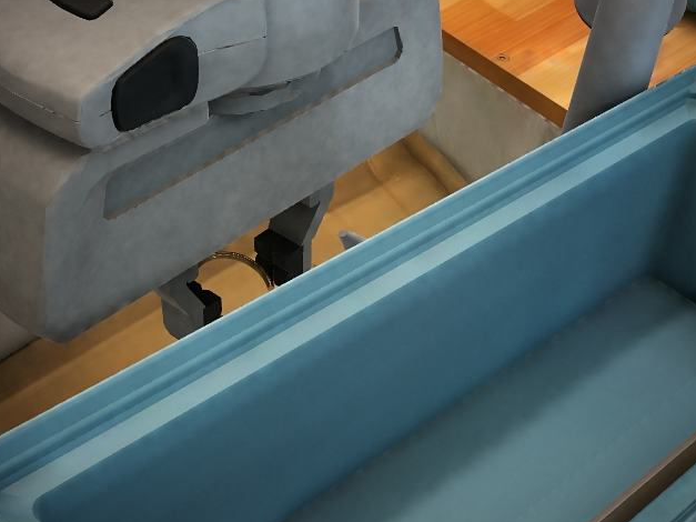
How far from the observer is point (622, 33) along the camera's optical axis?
0.383 meters

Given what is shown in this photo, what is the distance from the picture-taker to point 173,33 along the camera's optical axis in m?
0.388

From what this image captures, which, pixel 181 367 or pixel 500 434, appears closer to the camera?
pixel 181 367

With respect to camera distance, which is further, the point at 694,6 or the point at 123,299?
the point at 694,6

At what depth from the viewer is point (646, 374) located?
0.396m

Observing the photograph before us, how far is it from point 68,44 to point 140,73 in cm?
2.3

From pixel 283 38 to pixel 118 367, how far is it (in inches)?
9.87

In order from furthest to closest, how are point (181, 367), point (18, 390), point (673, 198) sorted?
point (18, 390) → point (673, 198) → point (181, 367)

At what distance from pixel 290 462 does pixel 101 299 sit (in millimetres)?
137

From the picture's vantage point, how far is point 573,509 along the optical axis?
0.350 metres

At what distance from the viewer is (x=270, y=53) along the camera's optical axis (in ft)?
1.356

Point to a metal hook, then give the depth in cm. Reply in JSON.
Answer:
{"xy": [225, 254], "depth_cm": 53.5}

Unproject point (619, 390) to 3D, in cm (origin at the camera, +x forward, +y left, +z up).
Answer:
(38.9, -7.8, -3.7)

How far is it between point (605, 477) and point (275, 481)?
9.5 cm

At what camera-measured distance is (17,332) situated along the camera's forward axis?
23.78 inches

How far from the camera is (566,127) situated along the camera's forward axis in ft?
1.357

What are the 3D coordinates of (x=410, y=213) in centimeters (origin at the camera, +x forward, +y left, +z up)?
(72.4, -3.3, 2.5)

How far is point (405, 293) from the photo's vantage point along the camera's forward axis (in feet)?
1.057
